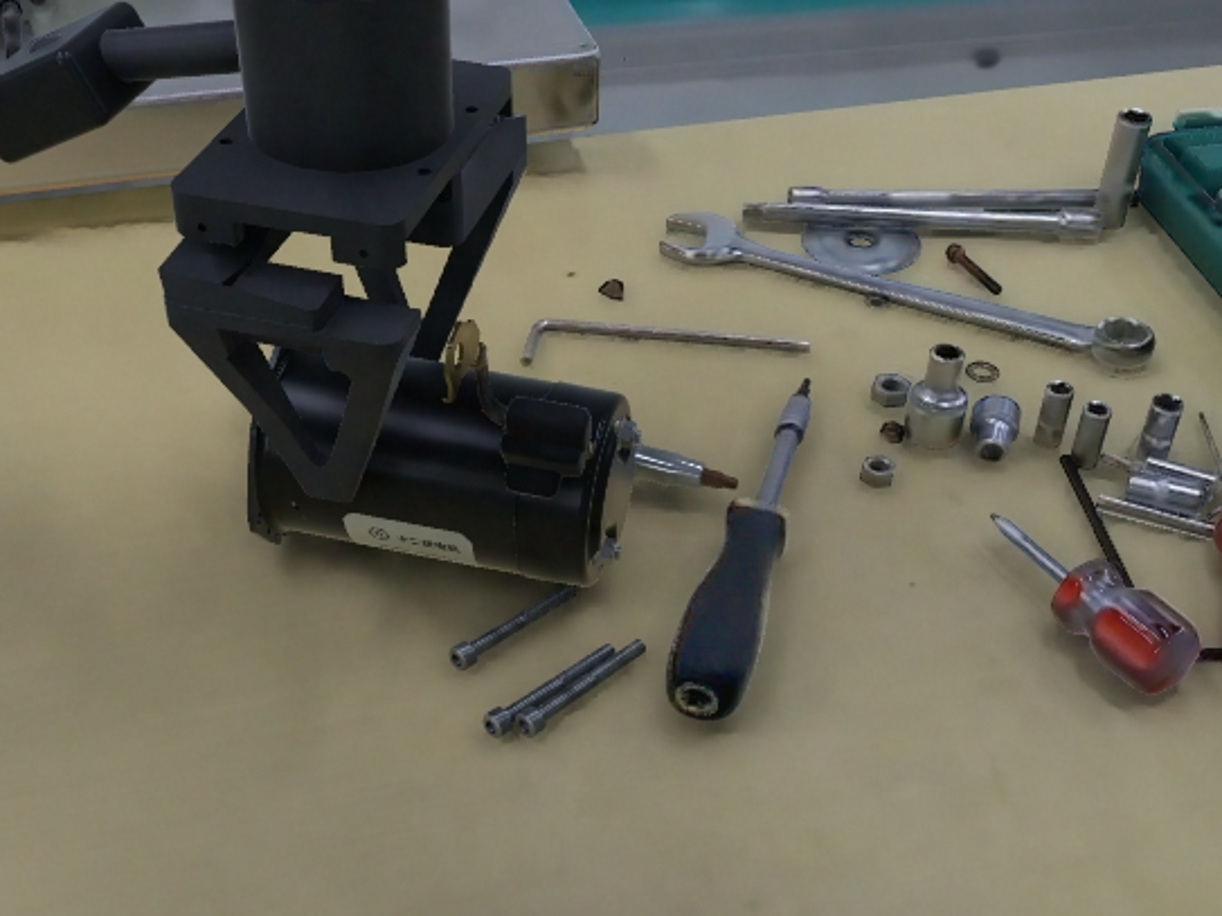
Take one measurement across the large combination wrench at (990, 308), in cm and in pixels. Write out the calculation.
Physical span ≈ 18.7 cm
Edges: (704, 241), (1154, 347)
Span in pixels = √((1154 - 704)² + (347 - 241)²) = 462 px
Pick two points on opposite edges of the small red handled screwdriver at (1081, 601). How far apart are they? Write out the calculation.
Physical span ≈ 2.5 cm
Edges: (1062, 627), (1111, 564)
Span in pixels = √((1111 - 1062)² + (627 - 564)²) = 80 px
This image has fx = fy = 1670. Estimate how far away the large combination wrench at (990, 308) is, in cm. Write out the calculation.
Depth = focal length × physical span / span in pixels = 1670 × 18.7 / 462 = 67.6 cm
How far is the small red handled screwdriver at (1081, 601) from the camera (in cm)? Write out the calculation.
Depth = focal length × physical span / span in pixels = 1670 × 2.5 / 80 = 52.2 cm
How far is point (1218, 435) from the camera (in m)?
0.622
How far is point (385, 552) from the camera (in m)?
0.558
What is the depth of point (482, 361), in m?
0.492
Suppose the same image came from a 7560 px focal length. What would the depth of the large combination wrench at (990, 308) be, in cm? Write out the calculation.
Depth = focal length × physical span / span in pixels = 7560 × 18.7 / 462 = 306.0 cm
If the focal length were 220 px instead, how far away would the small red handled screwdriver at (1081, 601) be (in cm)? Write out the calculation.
Depth = focal length × physical span / span in pixels = 220 × 2.5 / 80 = 6.9 cm
